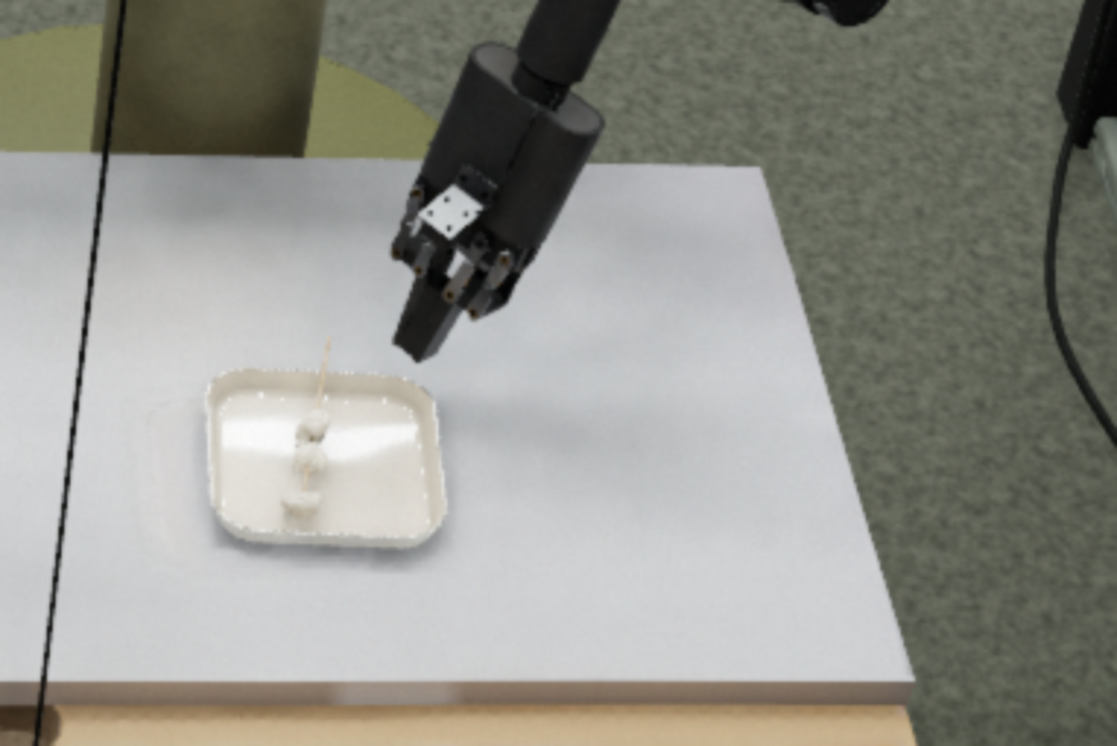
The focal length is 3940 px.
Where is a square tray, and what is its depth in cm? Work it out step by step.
Location: (361, 501)
Edges: (207, 457), (440, 457)
Apparent span = 440 - 207 = 233 px
Real span: about 15.1 cm
Distance from the camera = focal length * real span / apparent span = 3940 * 15.1 / 233 = 255.3 cm
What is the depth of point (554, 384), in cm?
262.7
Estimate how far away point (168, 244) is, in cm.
268.8
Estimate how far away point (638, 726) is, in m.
2.431
